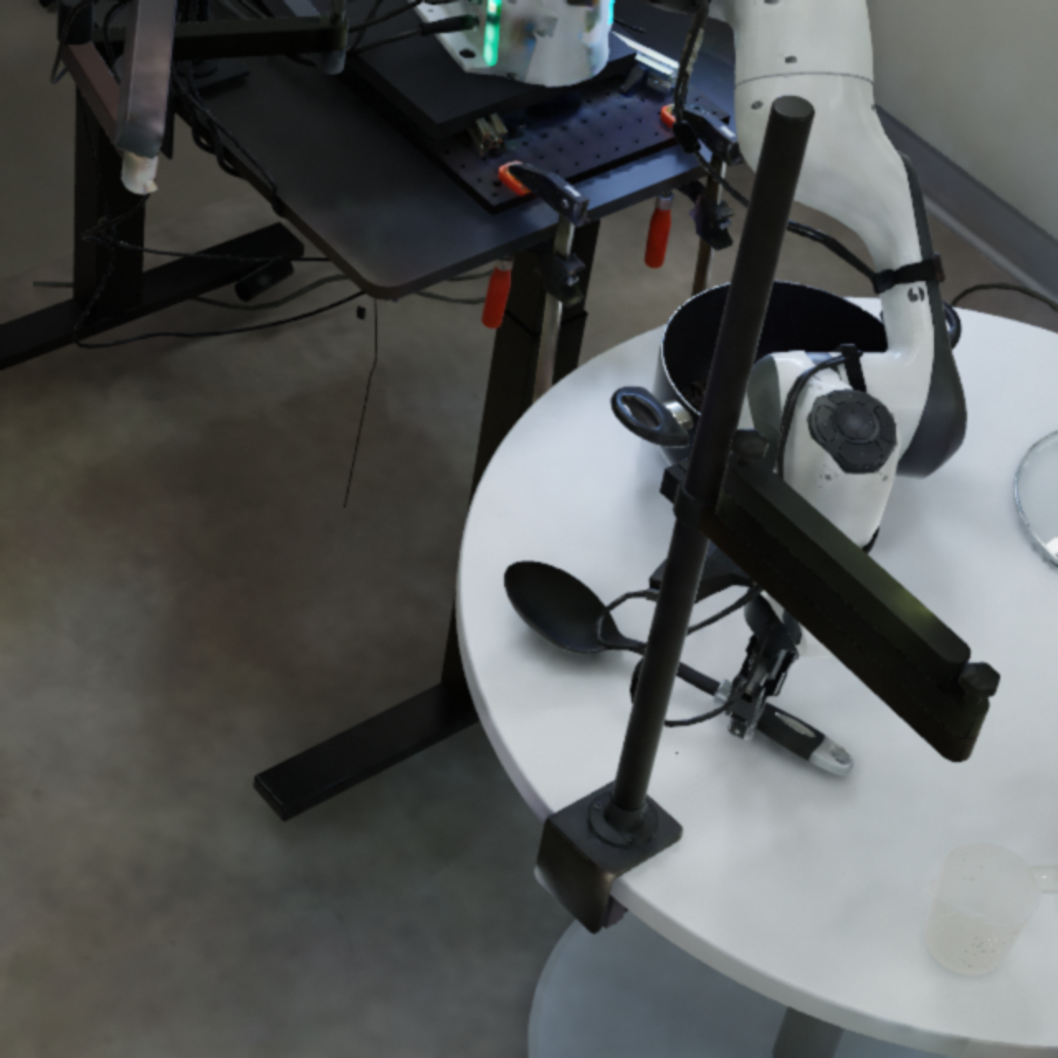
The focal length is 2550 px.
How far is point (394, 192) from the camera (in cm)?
241.1
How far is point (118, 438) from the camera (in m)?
3.390
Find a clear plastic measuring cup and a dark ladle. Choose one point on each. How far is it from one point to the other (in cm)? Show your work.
Clear plastic measuring cup: at (997, 910), depth ~ 204.9 cm
Dark ladle: at (551, 615), depth ~ 223.1 cm
Difference in the image plane ~ 42.4 cm
Depth difference = 223.1 - 204.9 = 18.2 cm
Total distance = sqrt(difference in the image plane**2 + depth difference**2) = sqrt(42.4**2 + 18.2**2) = 46.1 cm
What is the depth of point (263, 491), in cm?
335.5
